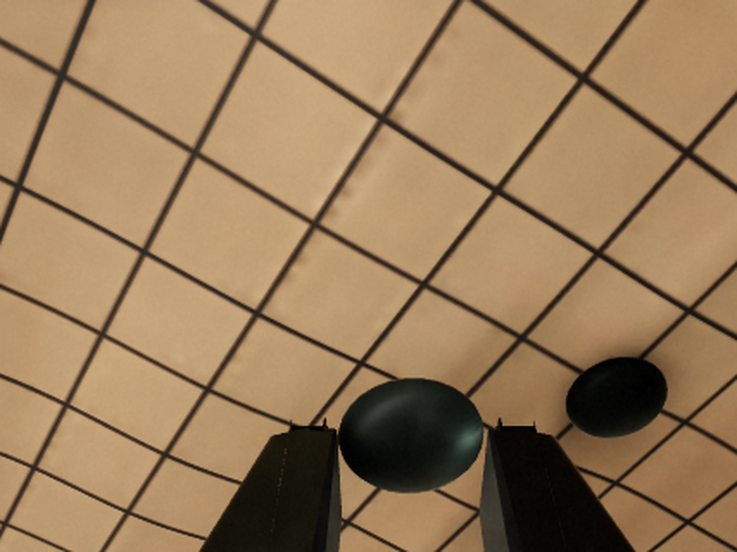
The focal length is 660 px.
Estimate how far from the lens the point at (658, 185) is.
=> around 4.5 in
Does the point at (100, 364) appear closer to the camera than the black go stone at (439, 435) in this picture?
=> no
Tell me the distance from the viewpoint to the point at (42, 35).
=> around 4.1 in
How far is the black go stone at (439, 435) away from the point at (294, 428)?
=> around 0.8 in
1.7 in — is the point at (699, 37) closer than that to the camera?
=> no
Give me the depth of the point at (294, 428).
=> around 3.7 in
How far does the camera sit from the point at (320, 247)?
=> around 4.7 in
